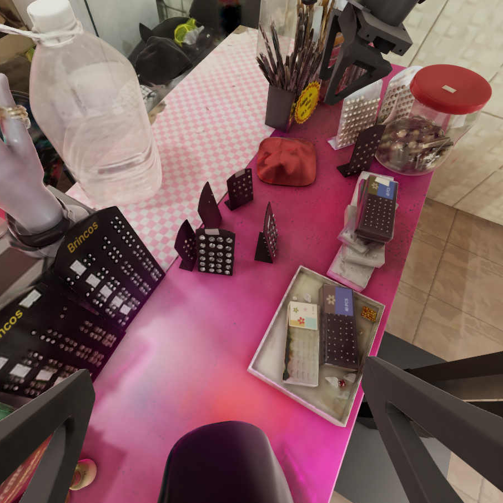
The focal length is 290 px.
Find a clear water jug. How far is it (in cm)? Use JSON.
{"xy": [117, 164], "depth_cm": 47.5}
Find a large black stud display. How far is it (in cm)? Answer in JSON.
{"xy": [28, 326], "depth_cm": 31.5}
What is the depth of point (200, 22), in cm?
157.2
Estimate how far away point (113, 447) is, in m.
0.385
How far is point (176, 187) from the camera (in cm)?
59.6
